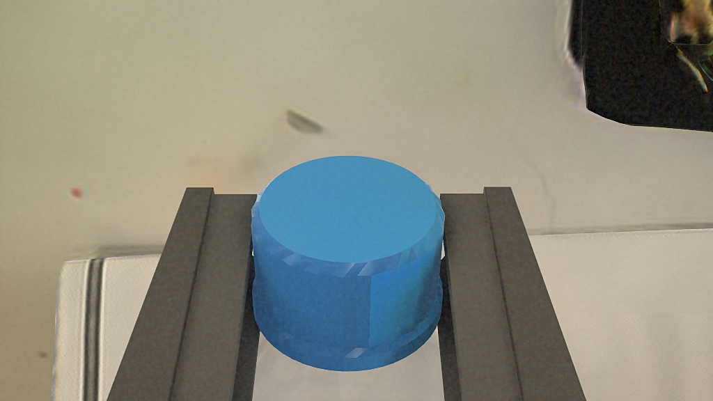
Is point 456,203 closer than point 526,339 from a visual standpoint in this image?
No

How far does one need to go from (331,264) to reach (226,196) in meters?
0.03

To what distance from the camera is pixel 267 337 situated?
0.13 meters

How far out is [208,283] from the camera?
123 millimetres

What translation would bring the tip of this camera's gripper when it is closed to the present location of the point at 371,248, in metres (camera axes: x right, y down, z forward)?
(0.004, 0.000, -0.025)

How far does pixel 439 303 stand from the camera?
13.6 centimetres

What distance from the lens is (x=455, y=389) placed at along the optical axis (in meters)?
0.13

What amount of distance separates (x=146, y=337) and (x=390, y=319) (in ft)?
0.12

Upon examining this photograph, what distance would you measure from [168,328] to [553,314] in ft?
0.18

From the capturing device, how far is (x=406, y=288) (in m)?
0.12

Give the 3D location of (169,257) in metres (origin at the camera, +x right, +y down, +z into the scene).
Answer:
(-0.029, 0.009, 0.126)

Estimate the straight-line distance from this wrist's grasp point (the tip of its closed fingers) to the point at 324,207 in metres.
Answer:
0.02

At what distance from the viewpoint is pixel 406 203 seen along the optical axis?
0.425ft

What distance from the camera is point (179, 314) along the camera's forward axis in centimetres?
11.7

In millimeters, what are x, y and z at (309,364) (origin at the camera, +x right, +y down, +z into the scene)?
(-7, 26, 129)

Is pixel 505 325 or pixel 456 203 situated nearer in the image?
pixel 505 325

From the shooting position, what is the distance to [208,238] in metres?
0.13

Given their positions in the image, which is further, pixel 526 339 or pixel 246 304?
pixel 246 304

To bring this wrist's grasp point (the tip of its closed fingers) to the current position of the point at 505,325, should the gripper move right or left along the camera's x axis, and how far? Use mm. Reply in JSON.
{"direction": "right", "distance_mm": 23}

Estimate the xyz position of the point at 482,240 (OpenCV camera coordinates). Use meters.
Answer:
(0.020, 0.006, 0.130)

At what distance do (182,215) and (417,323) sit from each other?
0.138ft

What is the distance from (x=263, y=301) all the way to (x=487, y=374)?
1.57 inches

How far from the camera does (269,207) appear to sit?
0.13m
